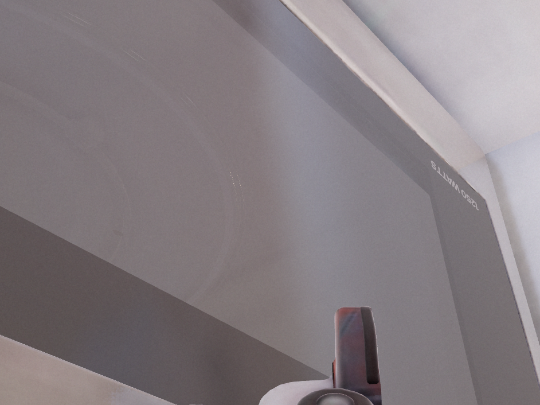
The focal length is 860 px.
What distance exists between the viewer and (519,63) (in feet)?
1.609

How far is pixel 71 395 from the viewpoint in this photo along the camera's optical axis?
0.167m

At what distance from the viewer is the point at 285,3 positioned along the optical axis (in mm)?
347

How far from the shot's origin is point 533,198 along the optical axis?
524mm

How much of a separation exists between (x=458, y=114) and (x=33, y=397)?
0.408 metres

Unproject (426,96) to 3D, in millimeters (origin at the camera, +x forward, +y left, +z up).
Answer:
(460, -84, 57)

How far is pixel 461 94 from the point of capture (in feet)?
1.669

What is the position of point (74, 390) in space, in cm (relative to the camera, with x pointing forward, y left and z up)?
(16.8, 3.8, -3.6)

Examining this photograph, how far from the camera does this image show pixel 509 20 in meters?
0.461

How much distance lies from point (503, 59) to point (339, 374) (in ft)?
1.260

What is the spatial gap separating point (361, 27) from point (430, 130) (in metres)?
0.066

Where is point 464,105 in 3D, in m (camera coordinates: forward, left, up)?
(0.517, -0.118, 0.058)

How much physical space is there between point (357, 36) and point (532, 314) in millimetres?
199

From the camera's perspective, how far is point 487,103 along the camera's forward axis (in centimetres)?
51.7

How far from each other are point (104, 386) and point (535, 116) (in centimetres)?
41.8

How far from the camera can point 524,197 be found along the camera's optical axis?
0.528m

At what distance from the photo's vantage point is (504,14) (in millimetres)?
457

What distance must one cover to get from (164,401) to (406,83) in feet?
0.945
